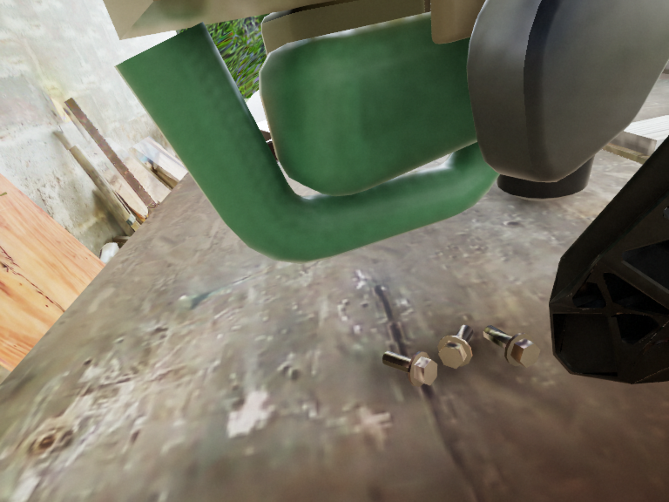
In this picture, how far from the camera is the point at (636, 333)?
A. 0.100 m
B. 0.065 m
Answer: B
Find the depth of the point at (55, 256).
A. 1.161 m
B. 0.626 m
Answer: A
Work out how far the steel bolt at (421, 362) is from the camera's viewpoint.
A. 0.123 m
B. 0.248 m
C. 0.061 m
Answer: A
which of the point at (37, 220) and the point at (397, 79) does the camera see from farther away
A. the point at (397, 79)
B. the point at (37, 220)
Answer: B
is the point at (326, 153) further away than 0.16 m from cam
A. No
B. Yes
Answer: A
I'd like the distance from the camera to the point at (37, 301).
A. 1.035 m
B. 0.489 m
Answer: A
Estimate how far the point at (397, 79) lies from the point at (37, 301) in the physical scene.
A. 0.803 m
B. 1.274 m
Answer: B
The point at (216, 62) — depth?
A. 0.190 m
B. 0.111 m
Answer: B
